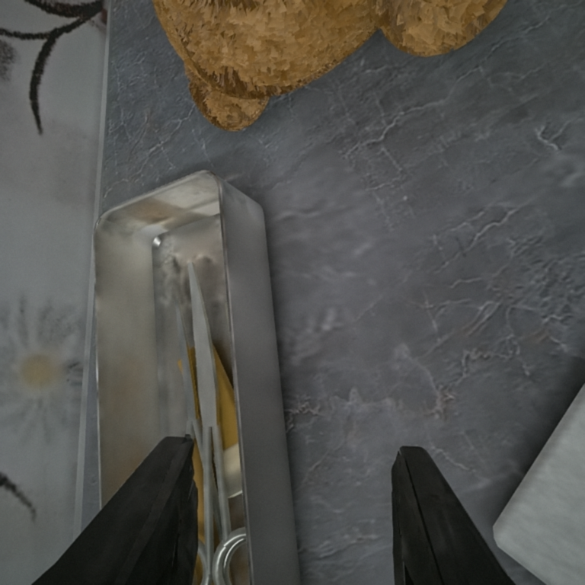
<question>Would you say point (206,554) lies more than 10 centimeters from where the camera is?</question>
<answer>yep</answer>
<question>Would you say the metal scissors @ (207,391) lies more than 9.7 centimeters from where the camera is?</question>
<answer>yep</answer>
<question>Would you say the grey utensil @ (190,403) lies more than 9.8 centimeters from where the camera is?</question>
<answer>yep</answer>
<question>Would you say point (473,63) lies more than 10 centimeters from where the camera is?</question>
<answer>yep</answer>
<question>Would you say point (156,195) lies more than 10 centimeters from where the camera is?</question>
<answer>yep</answer>
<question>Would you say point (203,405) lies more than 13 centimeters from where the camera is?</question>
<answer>yep</answer>
